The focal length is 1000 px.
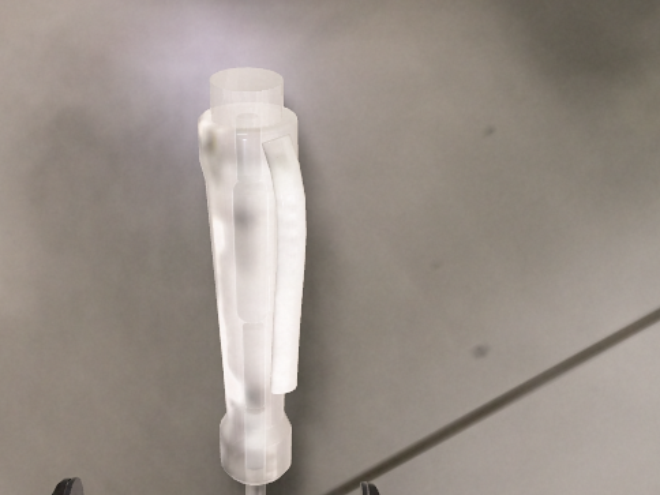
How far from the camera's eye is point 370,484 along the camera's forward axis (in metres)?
0.121

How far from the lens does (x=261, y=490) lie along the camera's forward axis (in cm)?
18.2

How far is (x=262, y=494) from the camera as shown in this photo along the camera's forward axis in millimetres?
183

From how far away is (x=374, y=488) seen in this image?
0.120 m

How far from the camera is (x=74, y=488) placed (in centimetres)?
12.0

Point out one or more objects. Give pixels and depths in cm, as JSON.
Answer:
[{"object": "clear tester screwdriver", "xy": [259, 445], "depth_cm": 17.0}]

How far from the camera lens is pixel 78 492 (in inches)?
4.81
